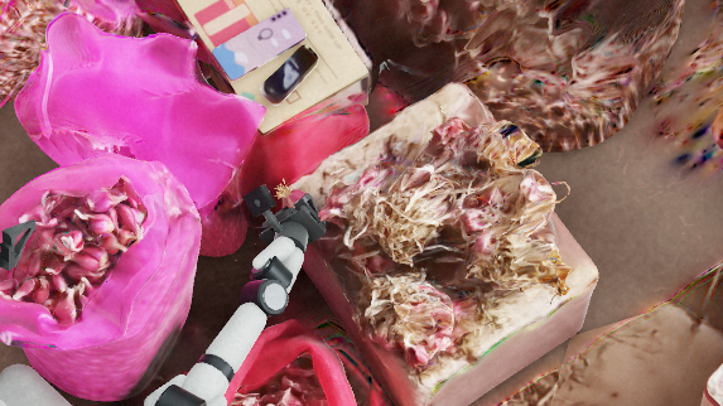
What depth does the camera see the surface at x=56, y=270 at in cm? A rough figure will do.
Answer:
445
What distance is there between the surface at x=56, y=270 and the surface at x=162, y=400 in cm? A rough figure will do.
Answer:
34
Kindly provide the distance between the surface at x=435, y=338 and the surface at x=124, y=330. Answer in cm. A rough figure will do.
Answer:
54
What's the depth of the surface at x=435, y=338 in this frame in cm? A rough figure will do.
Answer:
452
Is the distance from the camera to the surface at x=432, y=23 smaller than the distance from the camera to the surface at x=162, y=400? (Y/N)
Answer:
N
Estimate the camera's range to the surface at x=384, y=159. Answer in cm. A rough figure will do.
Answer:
467
